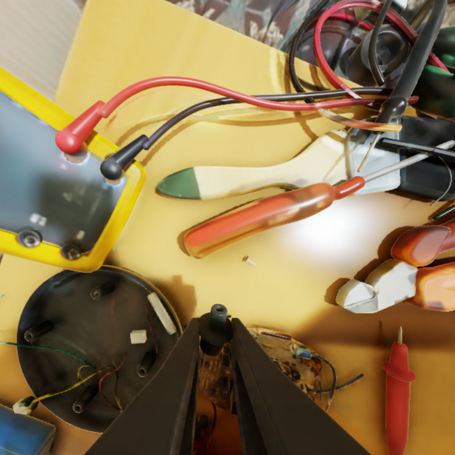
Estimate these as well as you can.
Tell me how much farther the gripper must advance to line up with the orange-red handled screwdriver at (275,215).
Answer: 3.6 centimetres
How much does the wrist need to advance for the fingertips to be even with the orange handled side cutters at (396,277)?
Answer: 2.9 centimetres
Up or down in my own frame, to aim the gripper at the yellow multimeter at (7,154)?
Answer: up
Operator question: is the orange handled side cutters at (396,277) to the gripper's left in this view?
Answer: no
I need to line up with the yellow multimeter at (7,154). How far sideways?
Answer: 9.2 centimetres left
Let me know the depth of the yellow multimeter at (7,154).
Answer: 8.0 centimetres
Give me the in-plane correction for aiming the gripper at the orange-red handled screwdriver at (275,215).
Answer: 3.4 centimetres right, 4.3 centimetres up
